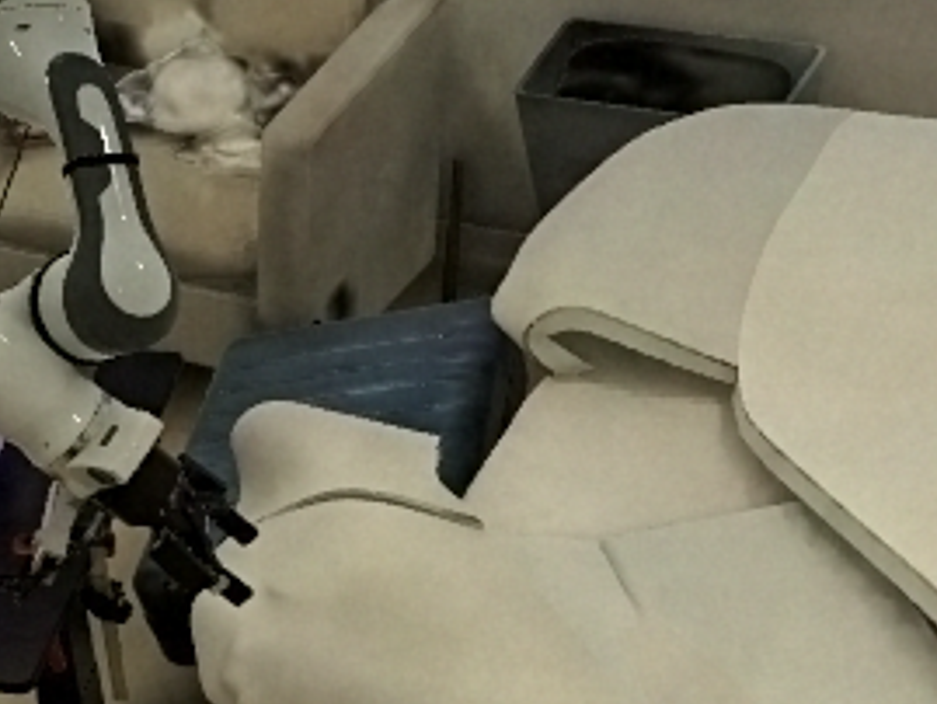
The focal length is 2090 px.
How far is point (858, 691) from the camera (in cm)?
220.9
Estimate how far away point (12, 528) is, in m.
2.299
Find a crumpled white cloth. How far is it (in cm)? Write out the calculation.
Pixel: (224, 137)
Edges: (174, 157), (223, 56)
Span in the image = sqrt((223 - 174)^2 + (157 - 56)^2) = 112 px
True span ≈ 19.2 cm
Distance = focal length * true span / span in the image = 2090 * 19.2 / 112 = 358.3 cm
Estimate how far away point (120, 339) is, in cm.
175.0
